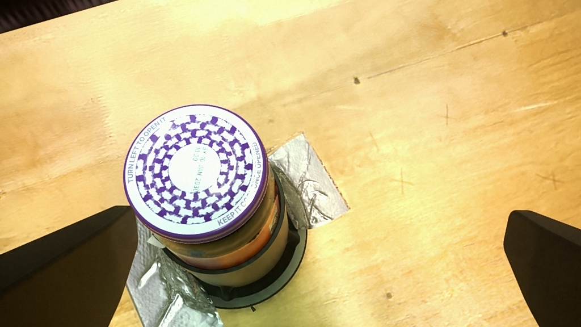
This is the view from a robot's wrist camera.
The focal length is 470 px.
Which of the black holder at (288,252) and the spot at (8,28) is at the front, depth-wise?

The black holder at (288,252), by the look of it.

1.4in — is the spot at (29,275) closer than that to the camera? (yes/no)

No.

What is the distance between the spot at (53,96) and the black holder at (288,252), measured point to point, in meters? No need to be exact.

approx 0.23m

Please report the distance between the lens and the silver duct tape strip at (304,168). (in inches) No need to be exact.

14in from the camera.

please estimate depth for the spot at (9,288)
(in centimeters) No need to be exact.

Depth: 7cm.

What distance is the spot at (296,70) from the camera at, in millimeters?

Estimated at 387mm.

